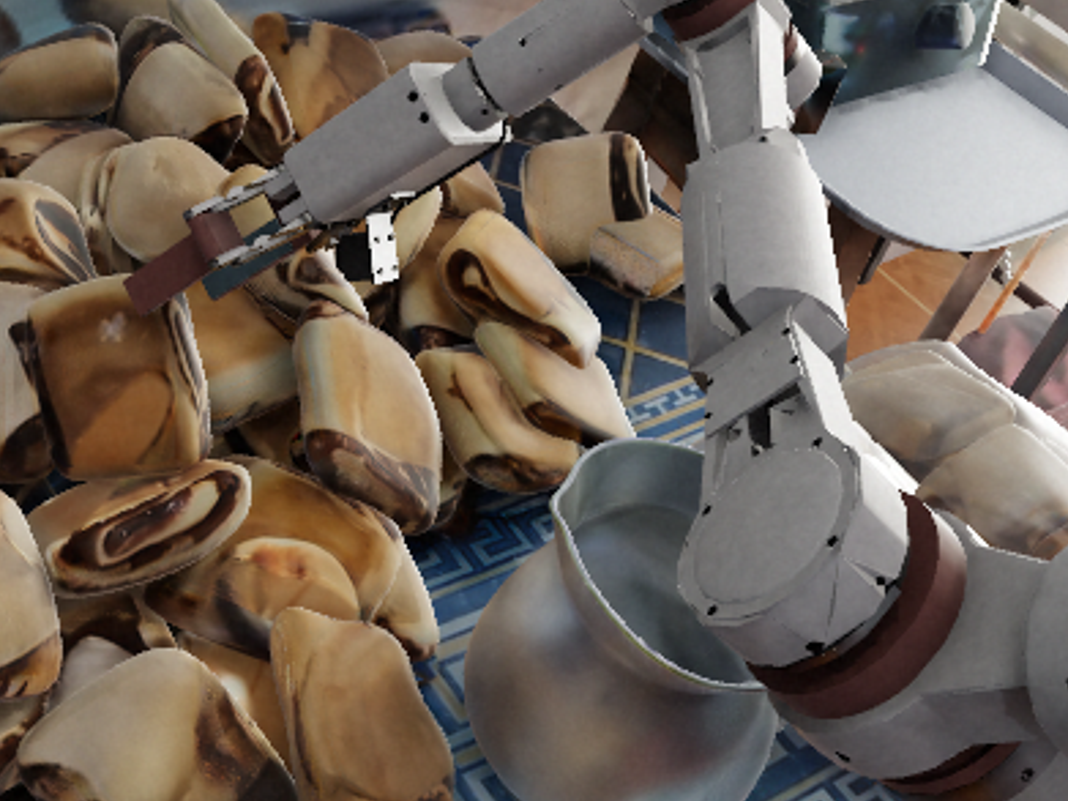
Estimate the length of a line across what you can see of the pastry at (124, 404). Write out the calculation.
Real size: about 10.7 cm
Endpoints: (99, 279), (138, 475)
Size in the image = sqrt((138 - 99)^2 + (475 - 279)^2) = 200 px
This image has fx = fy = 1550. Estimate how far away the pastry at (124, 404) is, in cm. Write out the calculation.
Distance = focal length * real size / size in the image = 1550 * 10.7 / 200 = 82.9 cm
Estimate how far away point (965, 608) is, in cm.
42.1
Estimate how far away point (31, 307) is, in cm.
84.9
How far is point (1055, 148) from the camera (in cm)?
138.5
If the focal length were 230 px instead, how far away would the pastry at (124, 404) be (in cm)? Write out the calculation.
Distance = focal length * real size / size in the image = 230 * 10.7 / 200 = 12.3 cm
